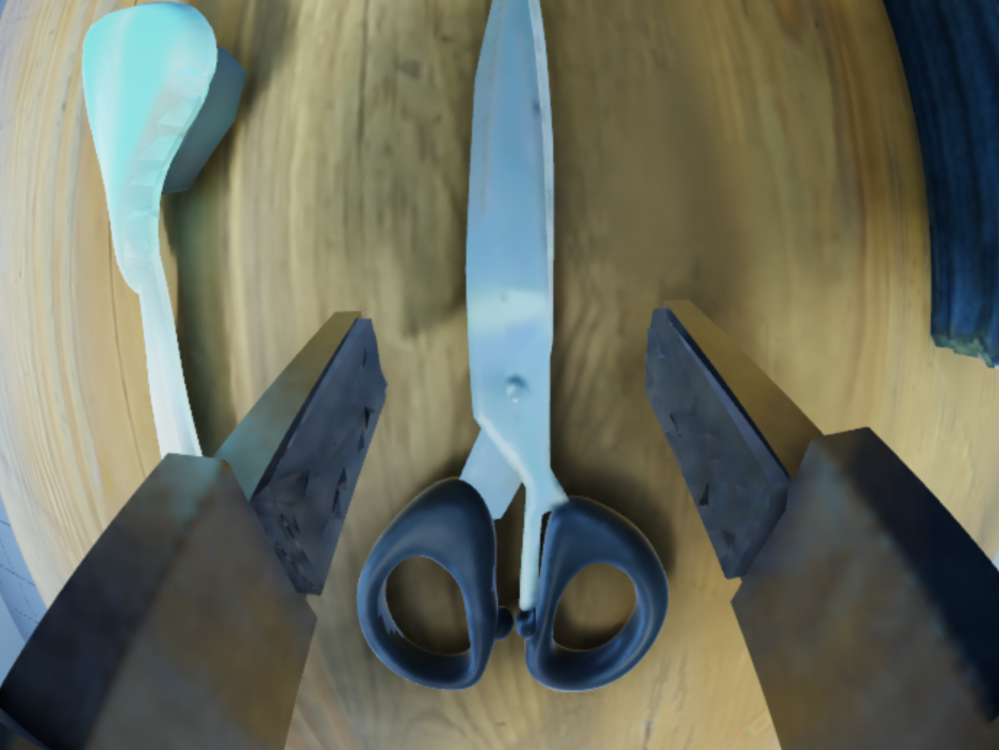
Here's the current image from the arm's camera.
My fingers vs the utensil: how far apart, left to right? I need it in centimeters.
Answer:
6.5 centimetres to the left.
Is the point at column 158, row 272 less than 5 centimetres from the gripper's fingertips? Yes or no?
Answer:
No.
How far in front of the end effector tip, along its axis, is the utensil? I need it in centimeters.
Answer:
1.1 centimetres.
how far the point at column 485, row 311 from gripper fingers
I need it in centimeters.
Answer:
1.2 centimetres.
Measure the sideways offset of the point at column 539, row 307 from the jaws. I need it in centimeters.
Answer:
0.5 centimetres to the right.
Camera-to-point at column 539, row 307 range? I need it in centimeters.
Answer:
8.0 centimetres.
